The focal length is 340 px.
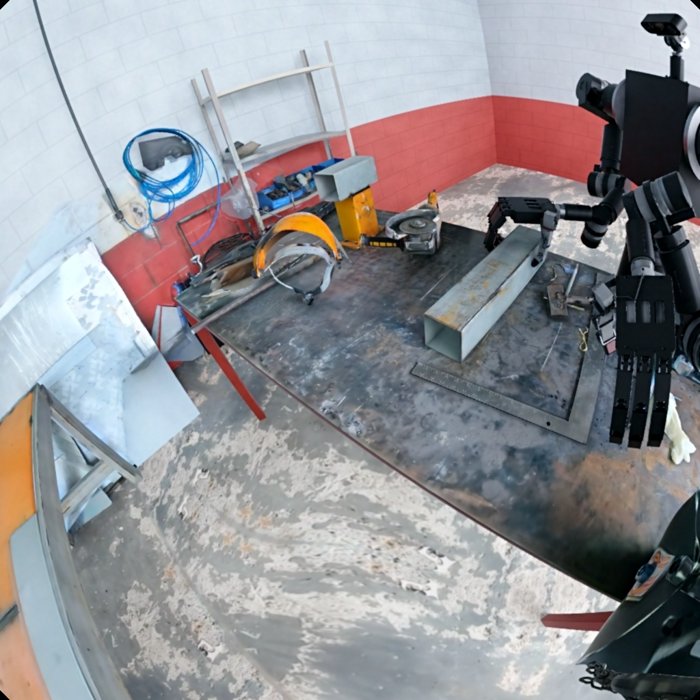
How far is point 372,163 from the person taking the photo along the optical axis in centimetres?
105.0

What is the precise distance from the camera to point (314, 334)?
0.893 meters

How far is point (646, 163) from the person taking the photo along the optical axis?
1.812 ft

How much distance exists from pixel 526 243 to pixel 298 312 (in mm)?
695

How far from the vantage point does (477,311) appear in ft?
2.262

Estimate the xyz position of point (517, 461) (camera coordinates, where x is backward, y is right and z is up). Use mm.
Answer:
(-543, 308, -204)

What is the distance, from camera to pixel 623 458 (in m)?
0.474

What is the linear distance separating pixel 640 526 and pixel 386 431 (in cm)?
54.0

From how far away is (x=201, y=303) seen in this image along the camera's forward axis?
45.12 inches

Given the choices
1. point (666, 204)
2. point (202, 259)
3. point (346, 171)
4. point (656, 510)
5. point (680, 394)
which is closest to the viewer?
point (666, 204)

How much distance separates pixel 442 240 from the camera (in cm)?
109.4

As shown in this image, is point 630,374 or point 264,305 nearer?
point 630,374

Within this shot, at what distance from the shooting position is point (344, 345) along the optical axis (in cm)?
84.1

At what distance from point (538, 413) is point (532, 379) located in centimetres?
9.0

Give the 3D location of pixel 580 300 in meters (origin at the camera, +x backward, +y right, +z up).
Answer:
(-0.743, 0.613, 0.132)

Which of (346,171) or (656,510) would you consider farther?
(346,171)

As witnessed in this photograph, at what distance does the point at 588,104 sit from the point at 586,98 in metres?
0.024

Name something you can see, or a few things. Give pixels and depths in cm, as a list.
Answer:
- metal bar (257, 289): 109.3 cm
- yellow face shield (301, 238): 111.4 cm
- rusty welded hammer (556, 295): 78.0 cm
- yellow angle grinder (423, 240): 93.9 cm
- grey rectangular tube (357, 177): 102.7 cm
- steel framing square (582, 407): 57.0 cm
